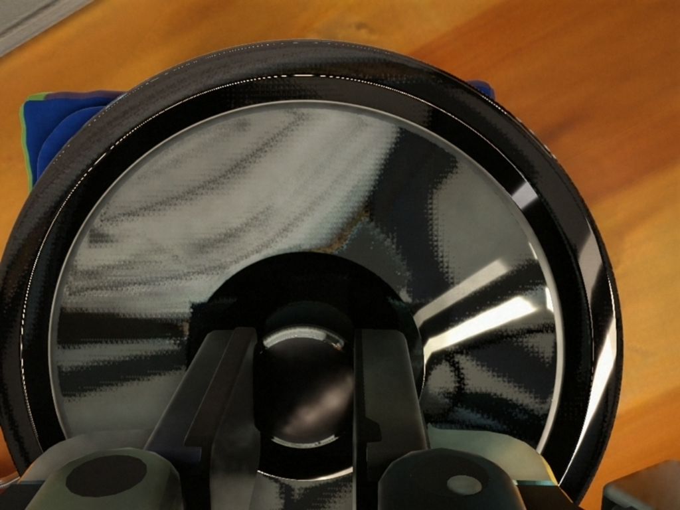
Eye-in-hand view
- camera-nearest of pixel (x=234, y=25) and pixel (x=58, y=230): pixel (x=58, y=230)
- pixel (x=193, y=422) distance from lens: 7.3 cm
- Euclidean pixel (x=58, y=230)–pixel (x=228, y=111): 3.2 cm
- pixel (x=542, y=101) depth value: 18.6 cm
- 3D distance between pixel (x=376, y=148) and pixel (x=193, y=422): 5.2 cm
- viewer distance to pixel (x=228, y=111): 10.6 cm
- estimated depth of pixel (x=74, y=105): 11.2 cm
